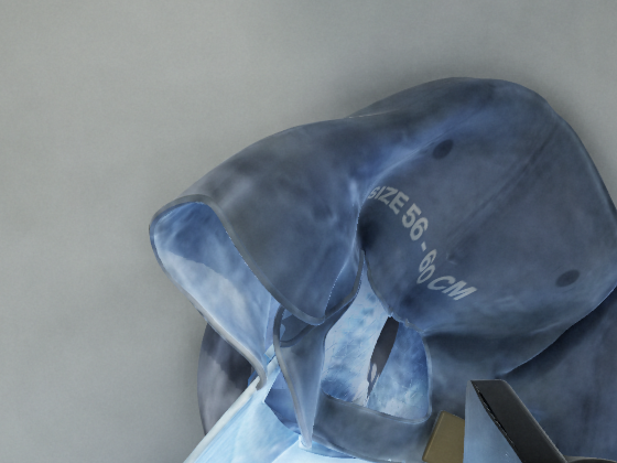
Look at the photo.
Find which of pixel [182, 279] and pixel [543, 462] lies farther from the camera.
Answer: Pixel [182, 279].
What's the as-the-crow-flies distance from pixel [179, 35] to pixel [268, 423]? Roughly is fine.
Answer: Approx. 13 centimetres.
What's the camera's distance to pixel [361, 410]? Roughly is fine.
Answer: Approx. 30 centimetres.
